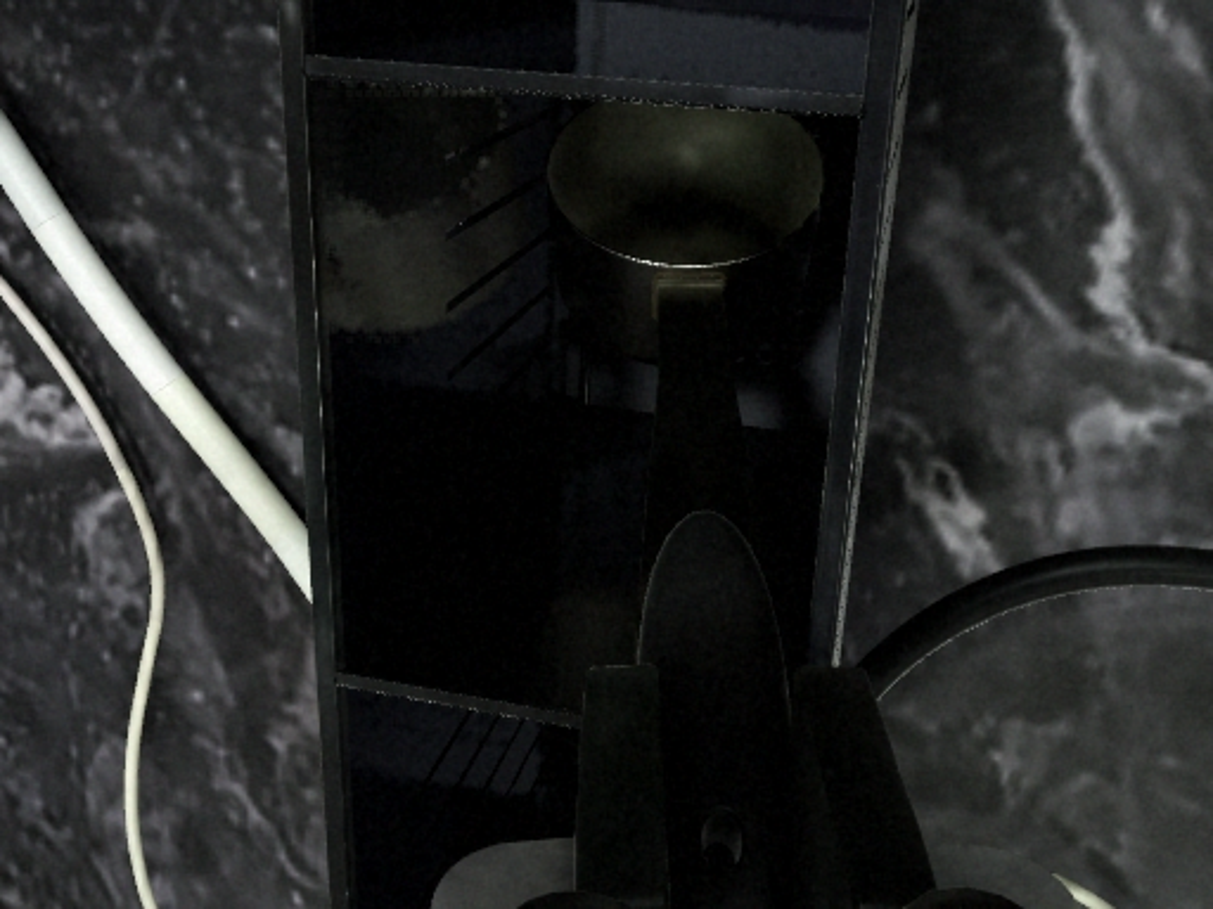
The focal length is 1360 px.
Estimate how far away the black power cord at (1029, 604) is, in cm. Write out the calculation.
Real span ≈ 5.9 cm
Edges: (860, 660), (1201, 549)
Apparent span = √((1201 − 860)² + (660 − 549)²) = 359 px
Distance from the camera = focal length × real span / apparent span = 1360 × 5.9 / 359 = 22.4 cm
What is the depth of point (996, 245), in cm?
23.3
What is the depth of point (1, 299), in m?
0.295
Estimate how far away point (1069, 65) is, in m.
0.219
